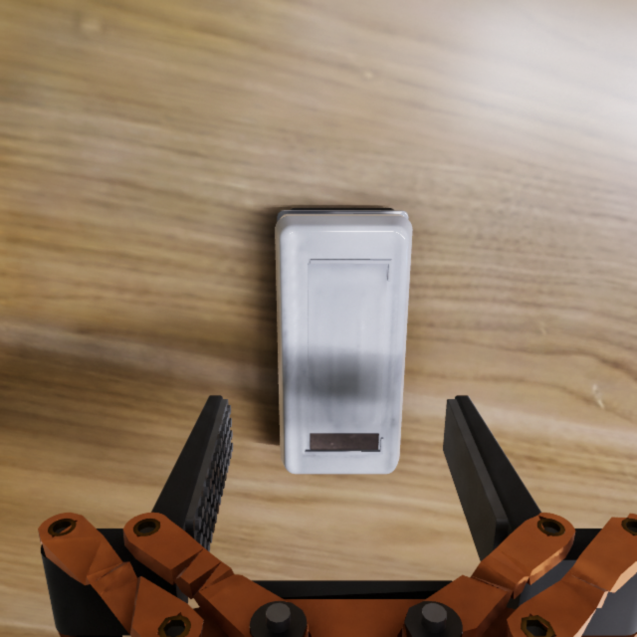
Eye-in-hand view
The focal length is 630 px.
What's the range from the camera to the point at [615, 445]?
296 mm.
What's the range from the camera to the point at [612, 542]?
136 mm.
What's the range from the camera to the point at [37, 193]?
254 mm.
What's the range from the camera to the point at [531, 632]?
116 mm.
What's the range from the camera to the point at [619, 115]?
243 mm.
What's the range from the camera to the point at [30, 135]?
245 mm.
